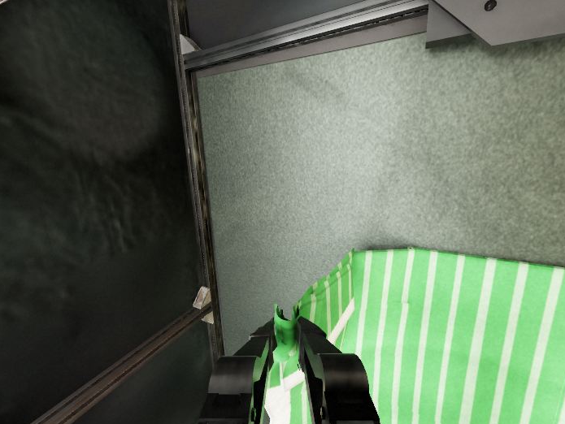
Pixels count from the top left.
depth of the spot at pixel (423, 313) - 31.4 cm
the spot at pixel (98, 256) camera range - 32.1 cm
depth to the spot at pixel (24, 91) - 24.8 cm
the spot at pixel (37, 194) camera range - 26.5 cm
camera-to-spot at pixel (185, 68) distance - 38.3 cm
spatial distance the spot at pixel (423, 313) to the spot at pixel (37, 194) - 45.8 cm
nearer of the spot at pixel (423, 377) and the spot at pixel (445, 78) - the spot at pixel (445, 78)
the spot at pixel (24, 91) / the spot at pixel (185, 68) distance - 20.0 cm
